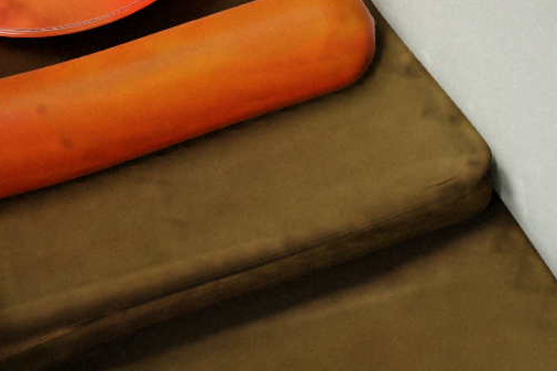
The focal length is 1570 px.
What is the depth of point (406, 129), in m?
0.343
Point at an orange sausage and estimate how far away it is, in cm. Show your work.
Position in the image: (148, 83)
Edge pixels: (109, 48), (140, 156)
Apparent size = √((140 − 109)² + (156 − 48)²) = 112 px
Physical size ≈ 2.5 cm
Depth = focal length × physical size / apparent size = 1570 × 2.5 / 112 = 35.0 cm
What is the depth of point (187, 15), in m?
0.367
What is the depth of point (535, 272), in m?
0.337
